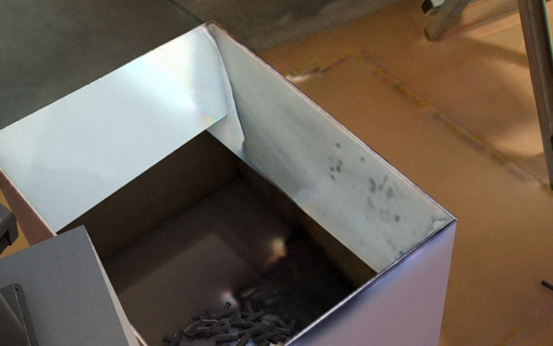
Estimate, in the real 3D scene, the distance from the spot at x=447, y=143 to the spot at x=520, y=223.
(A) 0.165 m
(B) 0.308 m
(A) 0.165 m
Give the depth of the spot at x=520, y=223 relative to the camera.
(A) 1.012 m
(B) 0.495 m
(A) 1.012 m
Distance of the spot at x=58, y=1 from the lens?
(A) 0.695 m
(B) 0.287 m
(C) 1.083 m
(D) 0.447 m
(C) 1.083 m
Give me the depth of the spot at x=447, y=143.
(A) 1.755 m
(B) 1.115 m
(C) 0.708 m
(B) 1.115 m
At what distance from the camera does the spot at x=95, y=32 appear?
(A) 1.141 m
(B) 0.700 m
(A) 1.141 m
